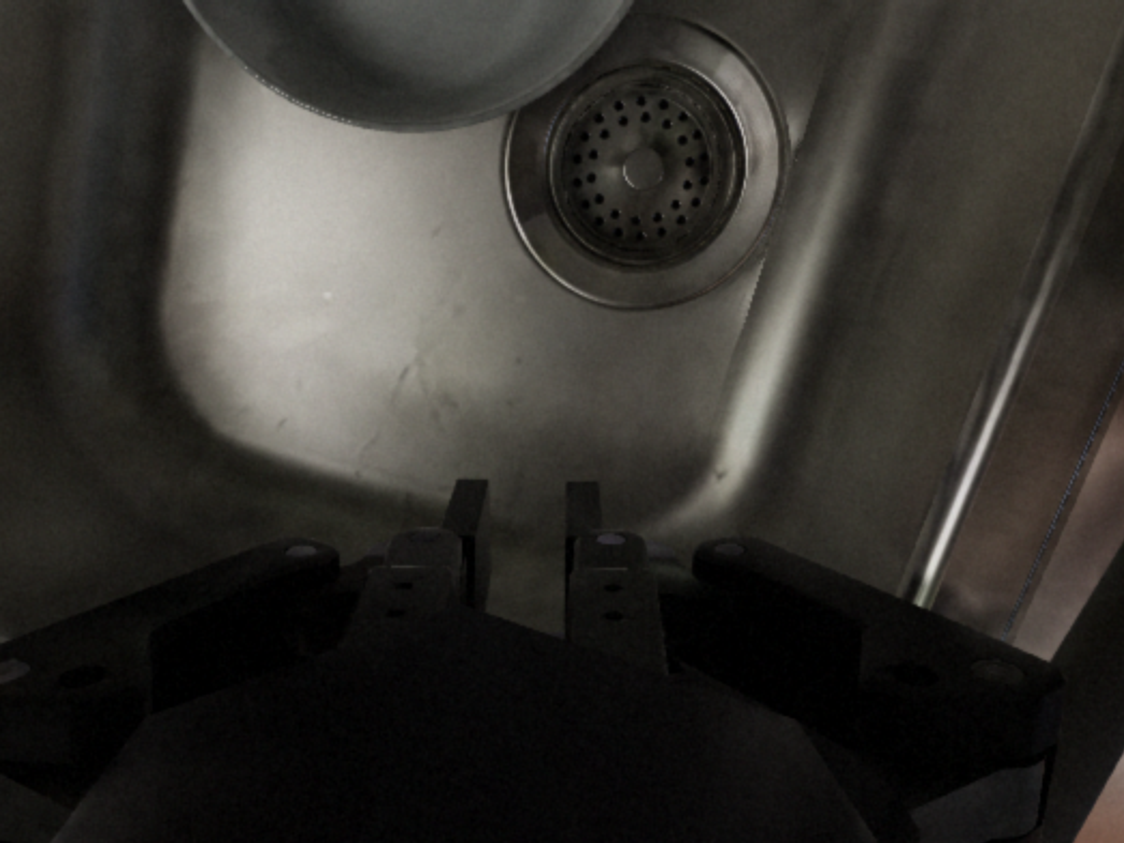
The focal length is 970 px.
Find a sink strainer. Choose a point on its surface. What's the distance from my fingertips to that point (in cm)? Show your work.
Where the fingertips would meet: at (528, 527), depth ≈ 20.5 cm
Sink strainer: at (617, 196), depth ≈ 43.9 cm
Ahead = object depth - fingertip depth = 43.9 - 20.5 = 23.4 cm
Right of the fingertips ≈ 3.2 cm
Down from the fingertips ≈ -13.4 cm
Straight-line distance = sqrt(ahead^2 + right^2 + down^2) = sqrt(23.4^2 + 3.2^2 + (-13.4)^2) = 27.2 cm
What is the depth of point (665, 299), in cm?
42.4
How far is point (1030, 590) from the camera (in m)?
0.297
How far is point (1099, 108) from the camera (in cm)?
26.1
